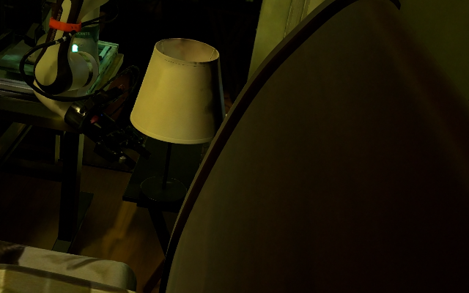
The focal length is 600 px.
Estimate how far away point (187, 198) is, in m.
1.300
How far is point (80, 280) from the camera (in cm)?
105.6
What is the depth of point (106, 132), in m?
1.521
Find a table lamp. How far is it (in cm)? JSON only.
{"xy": [182, 71], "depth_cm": 125.3}
